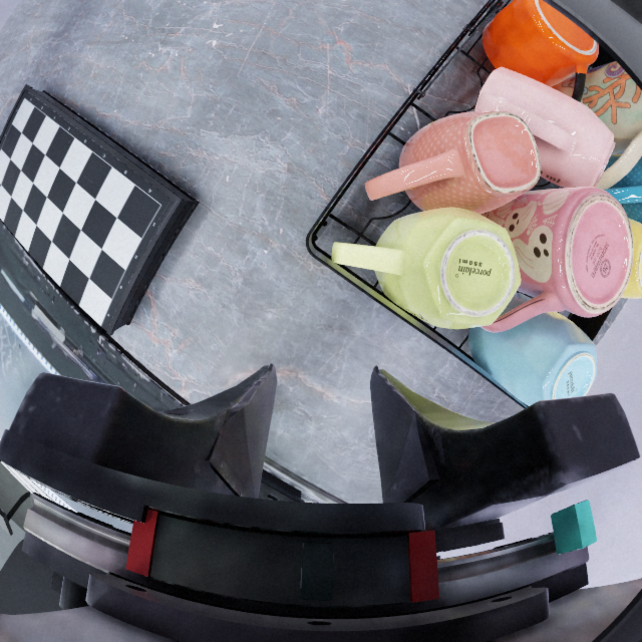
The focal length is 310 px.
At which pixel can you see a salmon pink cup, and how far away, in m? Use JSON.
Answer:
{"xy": [484, 166], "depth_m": 0.143}

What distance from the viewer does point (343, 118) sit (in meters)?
0.25

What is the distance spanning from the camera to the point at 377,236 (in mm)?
279

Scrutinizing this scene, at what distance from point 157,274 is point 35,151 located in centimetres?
22.2

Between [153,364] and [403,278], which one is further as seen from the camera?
[153,364]

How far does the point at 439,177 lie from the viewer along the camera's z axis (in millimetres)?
161

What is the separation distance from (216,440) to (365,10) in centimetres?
37.9

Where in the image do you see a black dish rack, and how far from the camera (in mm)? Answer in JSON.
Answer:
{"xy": [349, 272], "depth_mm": 261}

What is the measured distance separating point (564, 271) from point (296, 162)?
23.2 centimetres

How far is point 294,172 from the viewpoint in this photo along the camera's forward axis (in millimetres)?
262

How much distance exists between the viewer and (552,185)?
0.26 meters

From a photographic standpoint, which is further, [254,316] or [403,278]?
[254,316]

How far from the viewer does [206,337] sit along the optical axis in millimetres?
311

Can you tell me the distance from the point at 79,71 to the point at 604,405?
499 millimetres

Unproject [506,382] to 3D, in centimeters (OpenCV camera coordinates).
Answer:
(15.0, 5.0, 22.0)

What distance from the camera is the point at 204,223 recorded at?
0.28 m

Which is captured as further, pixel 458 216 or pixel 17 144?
pixel 17 144

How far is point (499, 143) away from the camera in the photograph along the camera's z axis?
13.9 centimetres

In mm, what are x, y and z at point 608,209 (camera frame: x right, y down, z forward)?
(183, -71, 130)

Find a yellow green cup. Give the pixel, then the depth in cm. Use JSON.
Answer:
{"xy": [473, 277], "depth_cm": 15.5}
